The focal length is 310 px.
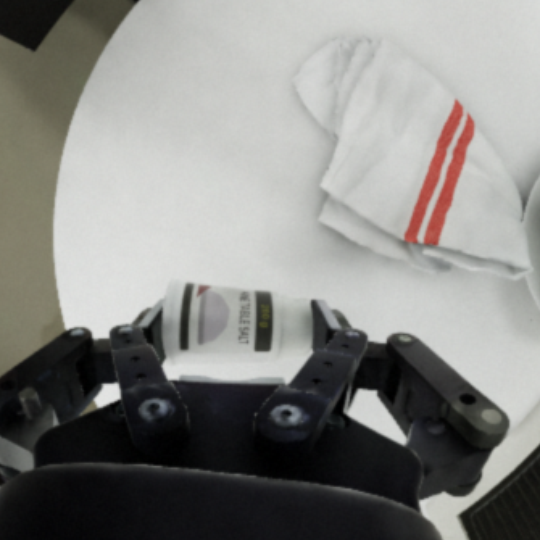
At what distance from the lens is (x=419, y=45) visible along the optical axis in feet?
0.636

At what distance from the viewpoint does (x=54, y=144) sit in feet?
3.064

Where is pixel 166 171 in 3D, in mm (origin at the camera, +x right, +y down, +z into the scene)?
(-82, -78, 231)

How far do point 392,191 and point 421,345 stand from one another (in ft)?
0.443

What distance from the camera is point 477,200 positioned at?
17.3cm

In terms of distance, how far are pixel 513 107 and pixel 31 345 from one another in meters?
1.737

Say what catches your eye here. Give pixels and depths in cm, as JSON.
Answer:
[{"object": "white container", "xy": [221, 336], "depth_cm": 13.3}, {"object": "white towel", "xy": [458, 208], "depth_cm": 17.5}]

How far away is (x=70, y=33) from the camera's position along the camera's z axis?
0.817m

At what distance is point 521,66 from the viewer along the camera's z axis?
187mm

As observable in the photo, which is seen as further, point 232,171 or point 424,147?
point 232,171

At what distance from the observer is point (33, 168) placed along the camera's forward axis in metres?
0.960

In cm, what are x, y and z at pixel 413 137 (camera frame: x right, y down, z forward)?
(10.3, -9.1, 19.2)

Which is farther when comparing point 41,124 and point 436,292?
point 41,124

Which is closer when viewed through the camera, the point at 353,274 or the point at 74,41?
the point at 353,274

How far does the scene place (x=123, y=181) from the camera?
235 millimetres

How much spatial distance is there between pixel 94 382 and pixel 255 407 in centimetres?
6.6

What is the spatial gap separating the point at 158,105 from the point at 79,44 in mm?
1157

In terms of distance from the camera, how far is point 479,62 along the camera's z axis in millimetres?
191
